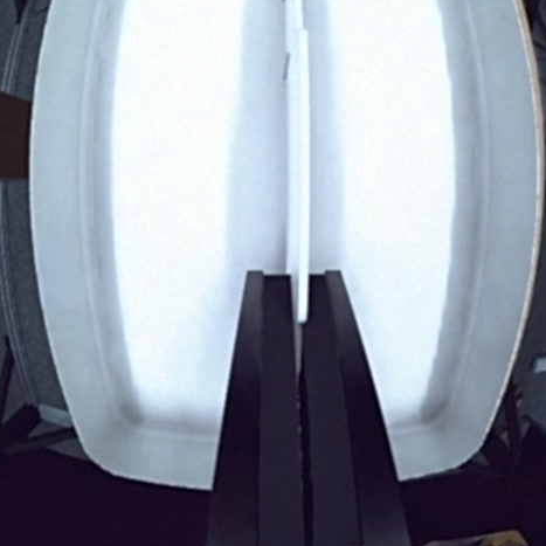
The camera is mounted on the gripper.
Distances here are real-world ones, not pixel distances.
How far is the spot at pixel (527, 385) located from the spot at pixel (179, 170)? roughly 169.5 centimeters
If you stretched a string from the spot at pixel (506, 263) straight to the spot at pixel (313, 398), how long would it be? Just about 8.6 centimeters.
Determine the additional camera distance of the spot at pixel (39, 7) over the spot at pixel (313, 398). Something like 65.1 centimeters.
Let me know the depth of the spot at pixel (25, 222). 92.4 centimeters from the camera.
How far is the spot at pixel (207, 185) from where the picture was taken? Somewhere near 10.7 centimeters.
Camera distance of the spot at pixel (527, 385)? The camera is 111.6 centimeters from the spot at pixel (527, 385).
Looking at this photo, what's the depth of the spot at pixel (506, 263)? Maybe 9.3 centimeters.
